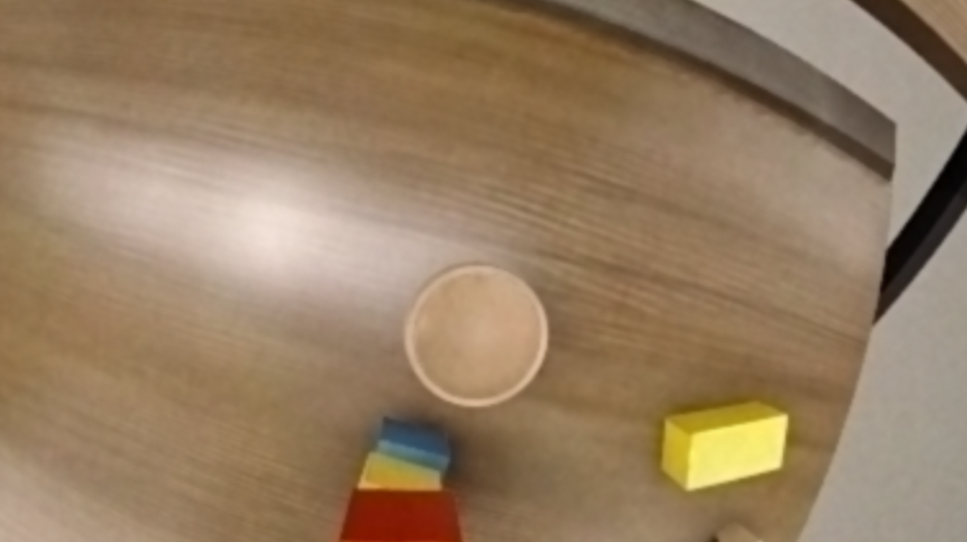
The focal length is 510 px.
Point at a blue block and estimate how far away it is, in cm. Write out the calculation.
Location: (433, 446)
Edge pixels: (377, 437), (449, 461)
Apparent span = √((449 − 377)² + (461 − 437)²) = 76 px
Actual span ≈ 3.1 cm
Distance = focal length × actual span / apparent span = 510 × 3.1 / 76 = 20.8 cm
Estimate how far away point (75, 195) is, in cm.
21.9
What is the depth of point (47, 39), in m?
0.215
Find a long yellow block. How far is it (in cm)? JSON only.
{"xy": [748, 435], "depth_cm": 19.9}
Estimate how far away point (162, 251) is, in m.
0.220
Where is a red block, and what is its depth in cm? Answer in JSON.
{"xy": [385, 538], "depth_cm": 10.8}
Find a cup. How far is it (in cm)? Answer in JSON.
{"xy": [479, 328], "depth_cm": 19.8}
